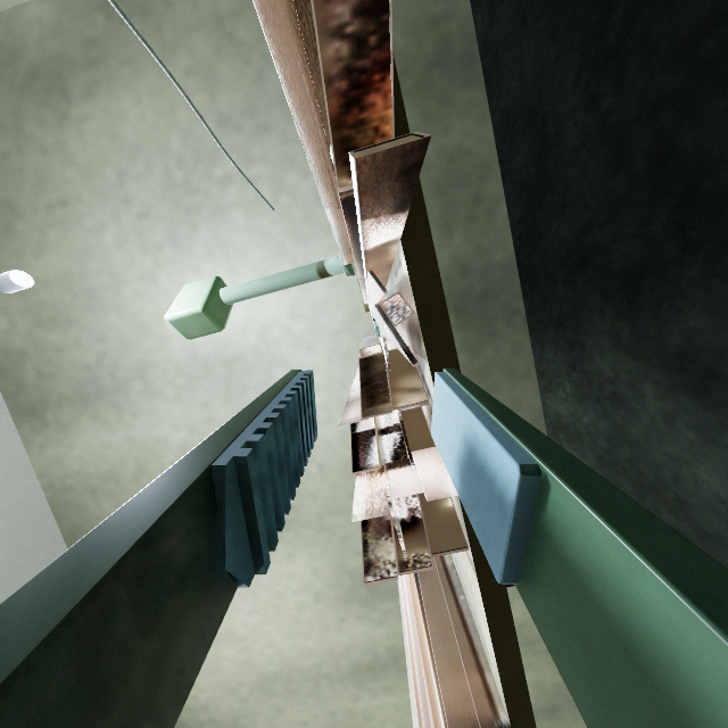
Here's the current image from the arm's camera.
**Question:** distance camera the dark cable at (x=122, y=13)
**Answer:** around 26.5 cm

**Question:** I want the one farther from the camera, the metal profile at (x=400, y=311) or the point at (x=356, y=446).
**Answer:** the point at (x=356, y=446)

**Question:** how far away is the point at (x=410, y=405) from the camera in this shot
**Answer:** around 17.6 cm

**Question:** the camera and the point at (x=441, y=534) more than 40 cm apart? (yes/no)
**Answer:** no

